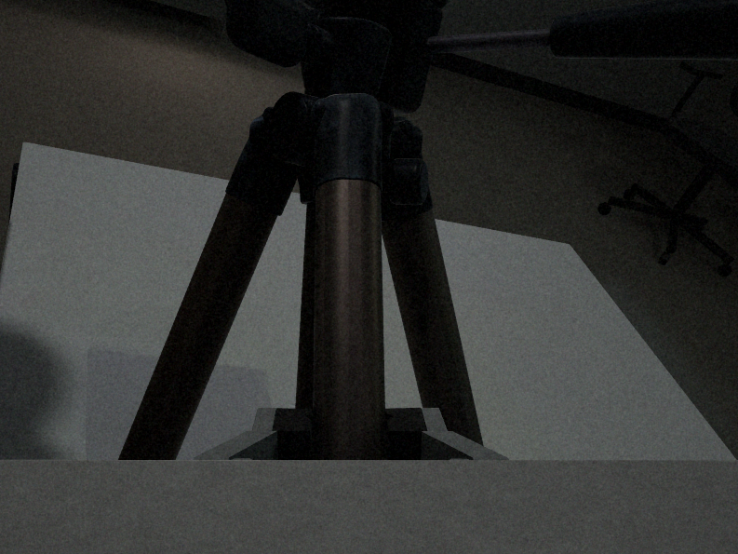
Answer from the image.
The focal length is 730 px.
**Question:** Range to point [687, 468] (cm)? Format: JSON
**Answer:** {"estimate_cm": 14.3}

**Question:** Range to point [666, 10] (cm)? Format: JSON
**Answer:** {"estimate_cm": 21.3}

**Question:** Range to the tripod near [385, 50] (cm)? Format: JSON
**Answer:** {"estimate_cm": 24.3}

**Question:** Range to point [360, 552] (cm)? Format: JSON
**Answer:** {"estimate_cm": 11.5}

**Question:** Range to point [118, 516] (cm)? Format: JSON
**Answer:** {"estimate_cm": 12.3}

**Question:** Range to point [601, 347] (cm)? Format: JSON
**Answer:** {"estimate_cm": 93.1}

